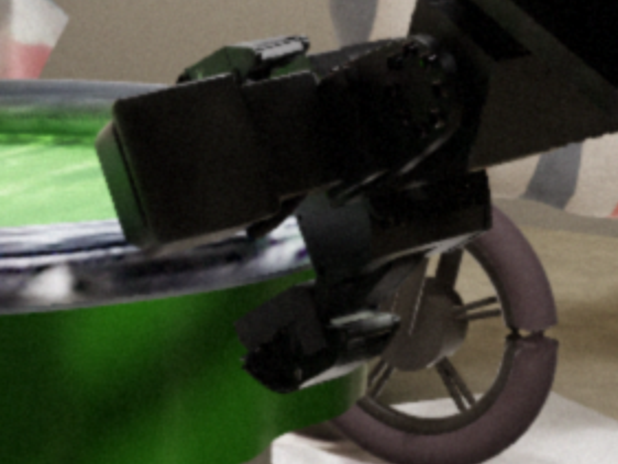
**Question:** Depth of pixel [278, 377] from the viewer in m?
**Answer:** Around 0.8m

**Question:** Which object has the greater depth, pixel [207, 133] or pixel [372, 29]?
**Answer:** Pixel [372, 29]

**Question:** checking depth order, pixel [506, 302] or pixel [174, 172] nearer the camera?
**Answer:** Pixel [174, 172]

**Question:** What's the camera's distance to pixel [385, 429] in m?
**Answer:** Around 2.3m

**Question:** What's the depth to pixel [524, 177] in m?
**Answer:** Around 2.3m

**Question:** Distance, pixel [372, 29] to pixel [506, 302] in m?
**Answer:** Around 0.3m

